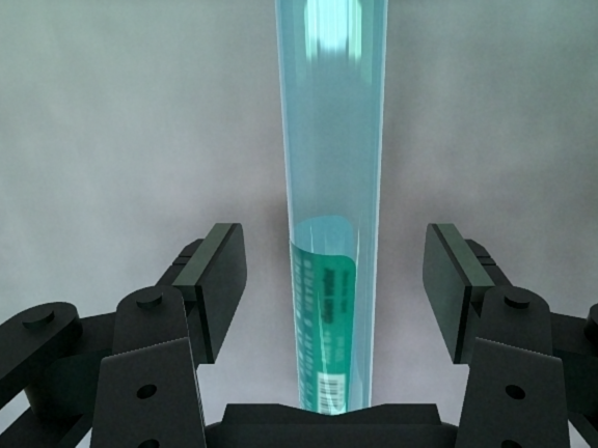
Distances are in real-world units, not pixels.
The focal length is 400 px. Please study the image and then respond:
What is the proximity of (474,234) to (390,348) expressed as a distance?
0.061 m

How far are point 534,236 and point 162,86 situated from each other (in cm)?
14.1

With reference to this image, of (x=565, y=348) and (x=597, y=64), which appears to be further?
(x=597, y=64)

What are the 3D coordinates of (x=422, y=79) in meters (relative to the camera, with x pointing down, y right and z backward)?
(-0.046, 0.039, -0.125)

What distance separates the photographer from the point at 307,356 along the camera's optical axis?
0.138m

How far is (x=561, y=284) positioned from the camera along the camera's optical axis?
15.1 cm

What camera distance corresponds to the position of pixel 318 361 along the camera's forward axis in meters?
0.136

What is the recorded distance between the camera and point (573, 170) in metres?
0.132

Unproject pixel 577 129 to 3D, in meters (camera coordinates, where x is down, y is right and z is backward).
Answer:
(-0.032, 0.093, -0.127)

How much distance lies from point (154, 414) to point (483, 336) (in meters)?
0.053

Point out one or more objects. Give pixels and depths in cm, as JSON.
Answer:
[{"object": "long toy", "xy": [332, 354], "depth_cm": 13.3}]

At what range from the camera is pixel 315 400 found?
14.5 centimetres

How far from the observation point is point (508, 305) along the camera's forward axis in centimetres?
7.5

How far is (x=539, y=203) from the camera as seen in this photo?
0.138m

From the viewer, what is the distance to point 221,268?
10.4 centimetres

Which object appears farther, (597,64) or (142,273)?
(142,273)

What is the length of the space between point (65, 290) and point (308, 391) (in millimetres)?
104

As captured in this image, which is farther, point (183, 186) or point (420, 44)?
point (183, 186)
